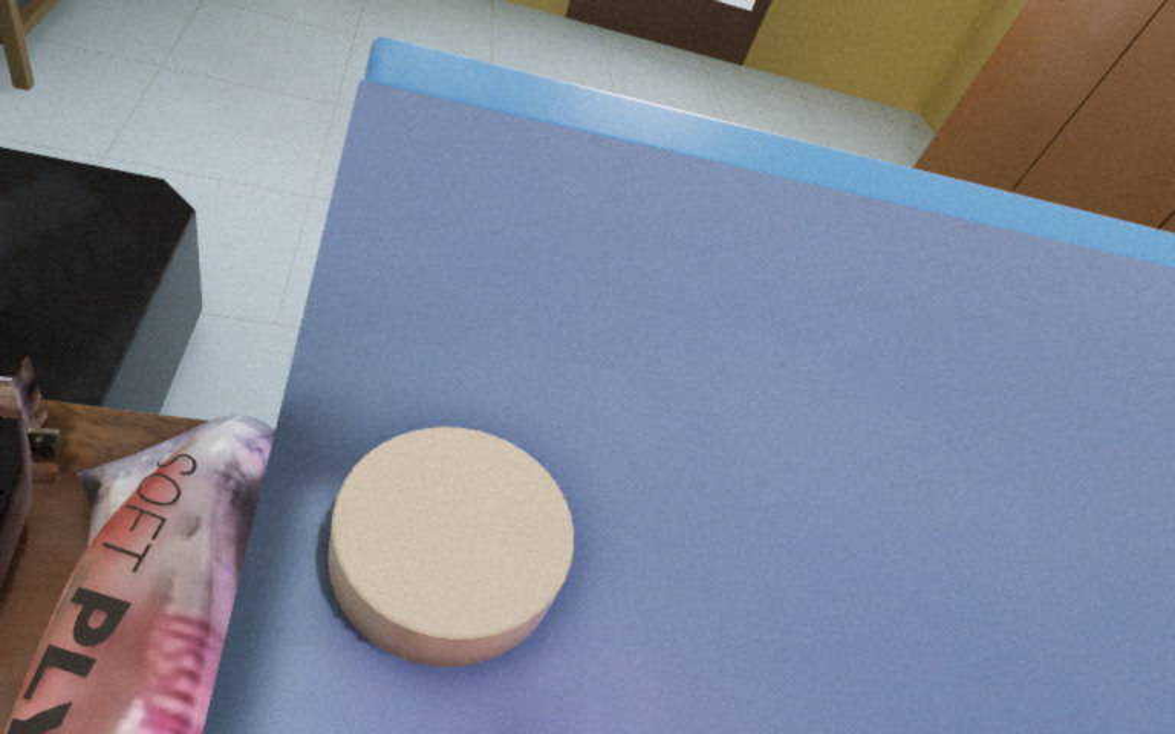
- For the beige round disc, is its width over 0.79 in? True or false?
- True.
